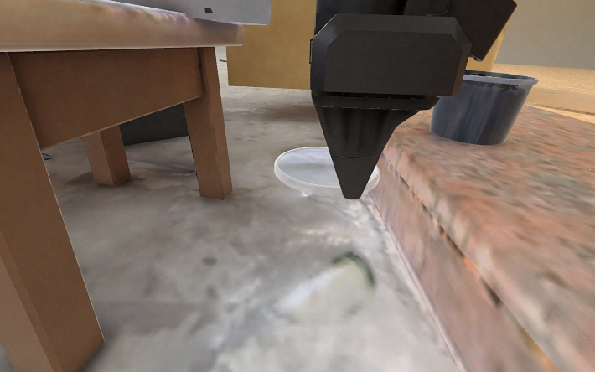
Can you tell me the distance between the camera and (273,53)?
0.54 m

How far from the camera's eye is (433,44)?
0.11 meters

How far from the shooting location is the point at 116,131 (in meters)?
0.30

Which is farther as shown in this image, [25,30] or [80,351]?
[80,351]

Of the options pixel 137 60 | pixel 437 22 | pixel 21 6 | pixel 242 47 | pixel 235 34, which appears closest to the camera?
pixel 21 6

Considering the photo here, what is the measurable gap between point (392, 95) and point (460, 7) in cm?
7.9

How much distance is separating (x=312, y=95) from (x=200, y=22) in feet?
0.34

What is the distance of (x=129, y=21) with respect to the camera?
0.426ft

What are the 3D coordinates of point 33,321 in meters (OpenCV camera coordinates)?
(-0.107, 0.055, 0.120)

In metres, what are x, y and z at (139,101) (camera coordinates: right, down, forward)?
(-0.093, -0.050, 0.176)

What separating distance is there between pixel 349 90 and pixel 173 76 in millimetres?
143

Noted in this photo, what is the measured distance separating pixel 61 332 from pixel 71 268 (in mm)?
28

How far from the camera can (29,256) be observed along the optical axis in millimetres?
116

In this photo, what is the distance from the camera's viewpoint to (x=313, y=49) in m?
0.12

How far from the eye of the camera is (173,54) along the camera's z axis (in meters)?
0.20

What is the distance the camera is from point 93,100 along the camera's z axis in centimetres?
14.4

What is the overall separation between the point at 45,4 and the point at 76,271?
0.11m

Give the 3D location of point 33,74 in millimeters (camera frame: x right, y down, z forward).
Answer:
(-102, -43, 116)

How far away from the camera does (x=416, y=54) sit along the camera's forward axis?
0.364 feet

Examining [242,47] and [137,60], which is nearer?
[137,60]

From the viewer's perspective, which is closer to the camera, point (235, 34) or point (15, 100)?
point (15, 100)

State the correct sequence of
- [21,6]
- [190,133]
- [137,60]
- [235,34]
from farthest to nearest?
1. [190,133]
2. [235,34]
3. [137,60]
4. [21,6]

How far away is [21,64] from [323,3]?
0.476ft
